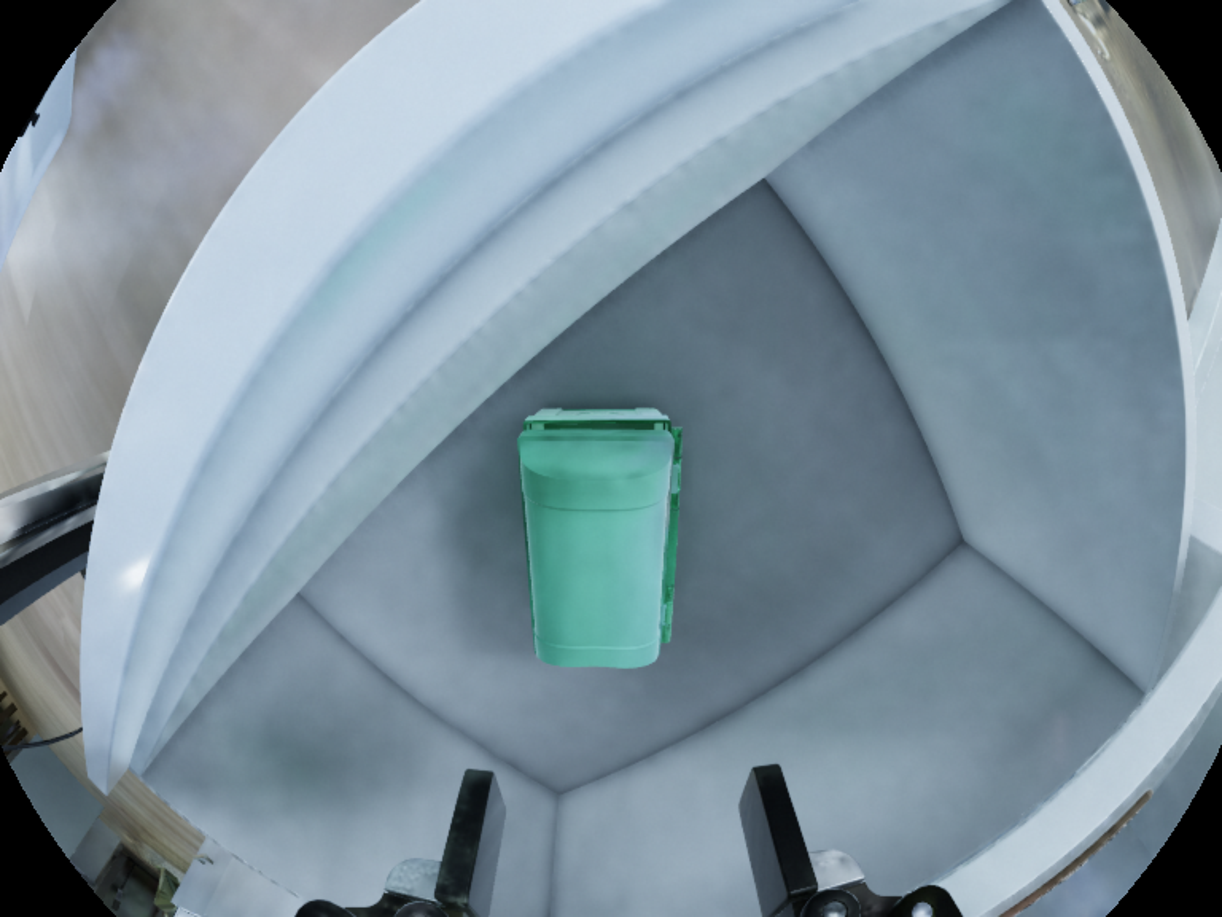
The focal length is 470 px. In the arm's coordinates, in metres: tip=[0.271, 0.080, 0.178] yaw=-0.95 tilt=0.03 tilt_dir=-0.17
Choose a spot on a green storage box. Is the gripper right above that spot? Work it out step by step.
Green storage box: pixel (581, 457)
Going straight down, the gripper lands at: (613, 565)
Gap right in the picture ≈ -0.014 m
Gap up in the picture ≈ 0.048 m
Picture right, in the arm's axes = (cos(yaw), sin(yaw)) = (cos(-0.95), sin(-0.95)) = (0.582, -0.813)
Picture up, in the arm's axes = (-sin(yaw), cos(yaw)) = (0.813, 0.582)
Move = gap right × picture right + gap up × picture up = -0.014 × (0.582, -0.813) + 0.048 × (0.813, 0.582) = (0.031, 0.039) m
Target = tip + move = (0.271, 0.080) + (0.031, 0.039) = (0.302, 0.119) m
Distance to move = √(0.031² + 0.039²) = 0.050 m
Lined up (within 0.02 m)? 0.050 ≥ 0.02, so no
